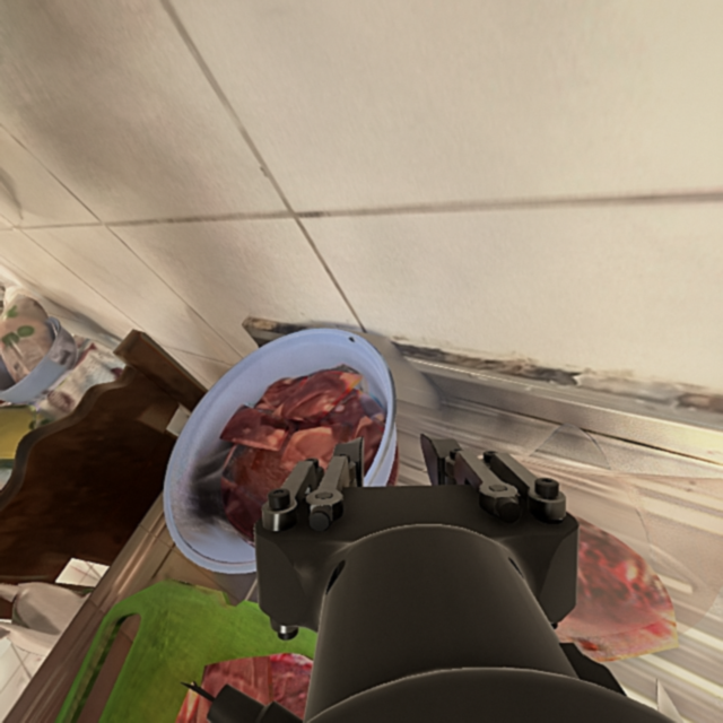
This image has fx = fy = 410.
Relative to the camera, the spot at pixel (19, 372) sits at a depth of 1.016 metres.
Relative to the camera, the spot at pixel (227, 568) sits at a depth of 0.306 metres.
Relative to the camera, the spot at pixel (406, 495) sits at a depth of 0.134 metres.
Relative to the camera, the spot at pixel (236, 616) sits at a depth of 0.370 metres.
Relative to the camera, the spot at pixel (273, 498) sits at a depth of 0.114 metres.
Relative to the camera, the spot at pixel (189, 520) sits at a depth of 0.374 metres.
